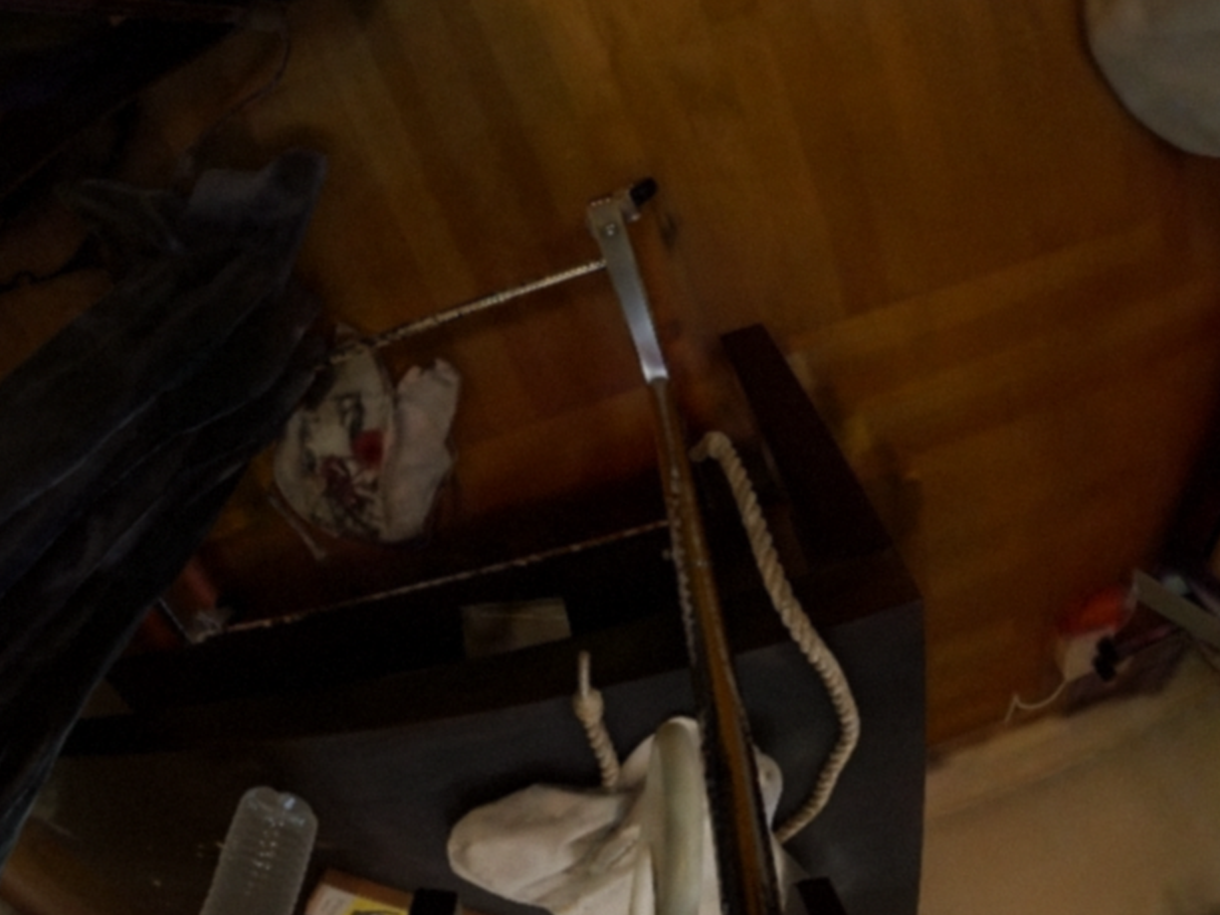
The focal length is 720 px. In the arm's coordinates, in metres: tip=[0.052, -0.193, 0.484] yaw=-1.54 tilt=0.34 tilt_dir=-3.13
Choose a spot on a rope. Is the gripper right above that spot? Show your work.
Rope: at (723, 454)
Going straight down, the gripper lands at: (598, 218)
Offset right in the picture ~ 0.078 m
Offset up in the picture ~ -0.107 m
Picture right, in the arm's axes = (cos(yaw), sin(yaw)) = (cos(-1.54), sin(-1.54)) = (0.031, -1.000)
Picture up, in the arm's axes = (-sin(yaw), cos(yaw)) = (1.000, 0.031)
Move = offset right * picture right + offset up * picture up = 0.078 * (0.031, -1.000) + (-0.107) * (1.000, 0.031) = (-0.105, -0.081) m
New position = tip + move = (0.052, -0.193) + (-0.105, -0.081) = (-0.053, -0.274) m
Distance to move = sqrt((-0.105)**2 + (-0.081)**2) = 0.133 m
Lined up (within 0.02 m)? 0.133 >= 0.02, so no
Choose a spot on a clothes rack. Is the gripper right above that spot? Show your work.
Clothes rack: at (743, 830)
Going straight down, the gripper lands at: (598, 218)
Offset right in the picture ~ 0.057 m
Offset up in the picture ~ -0.154 m
Picture right, in the arm's axes = (cos(yaw), sin(yaw)) = (cos(-1.54), sin(-1.54)) = (0.031, -1.000)
Picture up, in the arm's axes = (-sin(yaw), cos(yaw)) = (1.000, 0.031)
Move = offset right * picture right + offset up * picture up = 0.057 * (0.031, -1.000) + (-0.154) * (1.000, 0.031) = (-0.152, -0.062) m
New position = tip + move = (0.052, -0.193) + (-0.152, -0.062) = (-0.100, -0.255) m
Distance to move = sqrt((-0.152)**2 + (-0.062)**2) = 0.164 m
Lined up (within 0.02 m)? 0.164 >= 0.02, so no
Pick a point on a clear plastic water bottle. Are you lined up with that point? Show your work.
Clear plastic water bottle: at (275, 856)
Going straight down, the gripper lands at: (598, 218)
Offset right in the picture ~ -0.227 m
Offset up in the picture ~ -0.336 m
Picture right, in the arm's axes = (cos(yaw), sin(yaw)) = (cos(-1.54), sin(-1.54)) = (0.031, -1.000)
Picture up, in the arm's axes = (-sin(yaw), cos(yaw)) = (1.000, 0.031)
Move = offset right * picture right + offset up * picture up = -0.227 * (0.031, -1.000) + (-0.336) * (1.000, 0.031) = (-0.343, 0.217) m
New position = tip + move = (0.052, -0.193) + (-0.343, 0.217) = (-0.291, 0.024) m
Distance to move = sqrt((-0.343)**2 + 0.217**2) = 0.406 m
Lined up (within 0.02 m)? 0.406 >= 0.02, so no
